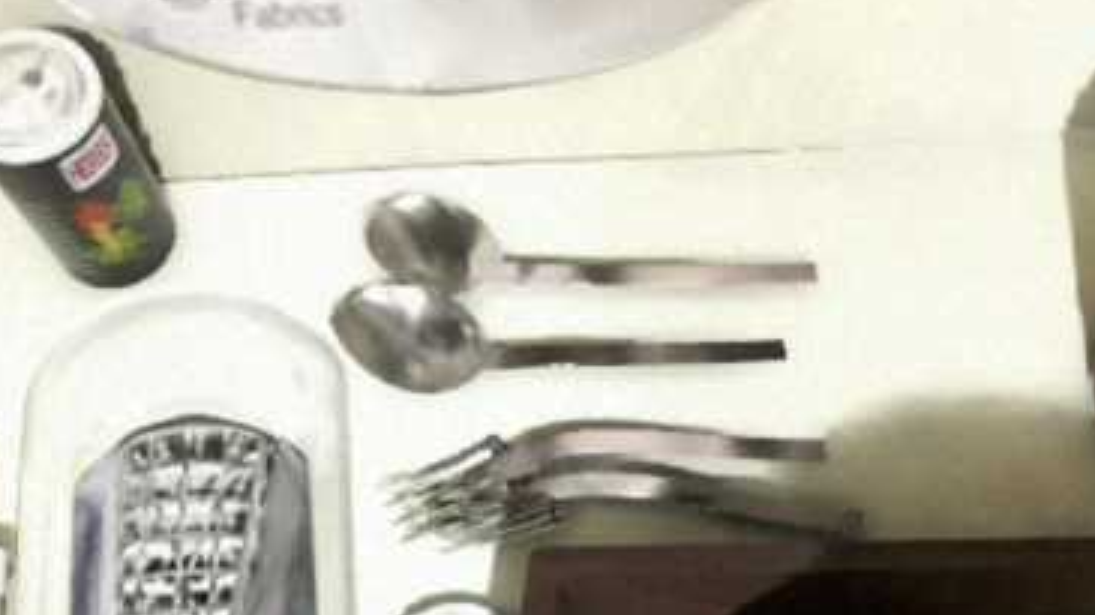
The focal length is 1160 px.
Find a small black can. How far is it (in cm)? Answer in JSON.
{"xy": [73, 205], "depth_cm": 35.5}
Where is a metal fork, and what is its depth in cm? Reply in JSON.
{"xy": [775, 451], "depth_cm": 40.1}
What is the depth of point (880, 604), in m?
0.36
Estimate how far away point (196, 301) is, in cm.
41.1
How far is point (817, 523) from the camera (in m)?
0.39
